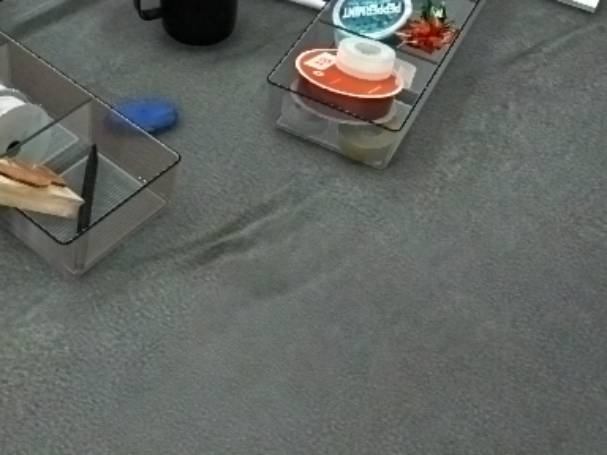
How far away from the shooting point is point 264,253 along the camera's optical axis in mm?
733

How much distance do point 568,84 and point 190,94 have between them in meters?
0.384

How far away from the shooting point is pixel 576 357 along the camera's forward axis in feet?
2.292

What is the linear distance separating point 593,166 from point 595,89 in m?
0.113

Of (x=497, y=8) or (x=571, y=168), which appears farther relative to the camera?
(x=497, y=8)

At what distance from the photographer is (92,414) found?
0.623 meters

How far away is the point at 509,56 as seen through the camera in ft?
3.064

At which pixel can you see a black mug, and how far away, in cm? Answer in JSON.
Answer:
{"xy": [184, 13], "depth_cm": 85.5}

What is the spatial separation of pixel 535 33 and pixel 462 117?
16.9cm

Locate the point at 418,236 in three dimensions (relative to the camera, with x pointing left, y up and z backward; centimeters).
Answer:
(-9.8, -0.8, -76.3)

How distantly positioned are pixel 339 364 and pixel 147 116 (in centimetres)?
30.0

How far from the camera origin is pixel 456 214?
78.4 centimetres

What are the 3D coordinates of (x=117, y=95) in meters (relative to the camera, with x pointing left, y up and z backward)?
(0.179, 0.127, -0.840)

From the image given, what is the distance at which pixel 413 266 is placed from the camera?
74.1 cm

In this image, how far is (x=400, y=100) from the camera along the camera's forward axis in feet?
2.863

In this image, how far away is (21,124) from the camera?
709mm

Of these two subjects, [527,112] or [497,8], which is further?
[497,8]
